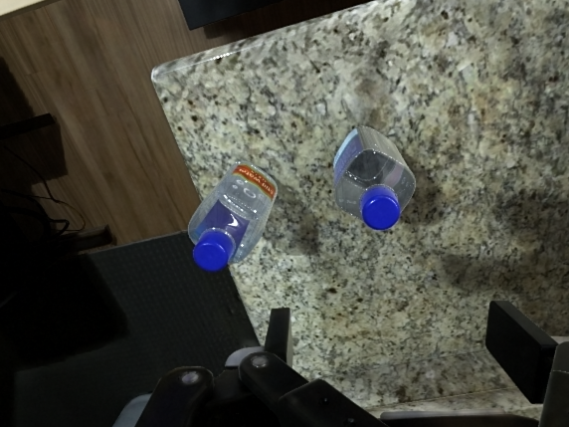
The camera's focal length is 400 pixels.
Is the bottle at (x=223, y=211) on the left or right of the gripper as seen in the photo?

From what I can see, left.

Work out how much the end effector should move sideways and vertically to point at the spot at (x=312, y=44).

24mm left and 161mm up, then it's aligned.

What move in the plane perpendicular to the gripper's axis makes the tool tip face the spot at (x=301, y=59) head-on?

35mm left and 147mm up, then it's aligned.

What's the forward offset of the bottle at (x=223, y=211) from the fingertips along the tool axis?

204mm ahead.

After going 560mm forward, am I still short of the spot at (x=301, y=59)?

no

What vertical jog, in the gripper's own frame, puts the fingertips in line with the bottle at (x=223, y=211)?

About 5mm up.

